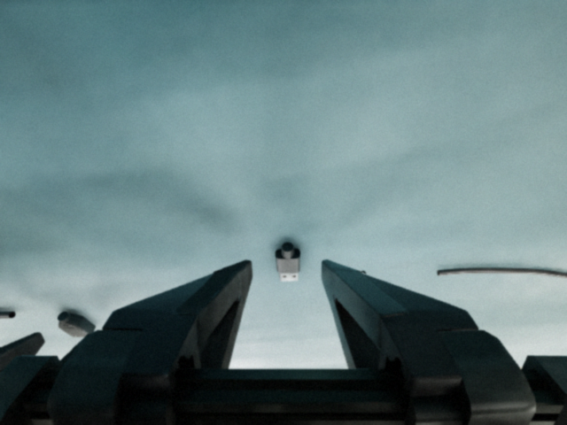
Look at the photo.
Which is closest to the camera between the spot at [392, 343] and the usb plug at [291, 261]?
spot at [392, 343]
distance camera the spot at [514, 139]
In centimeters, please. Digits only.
12.0
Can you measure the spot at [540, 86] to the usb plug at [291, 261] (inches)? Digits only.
5.1
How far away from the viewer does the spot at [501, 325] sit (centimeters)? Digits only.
28.0
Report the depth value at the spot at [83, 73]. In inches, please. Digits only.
3.9
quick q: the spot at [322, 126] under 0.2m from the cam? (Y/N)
Y.
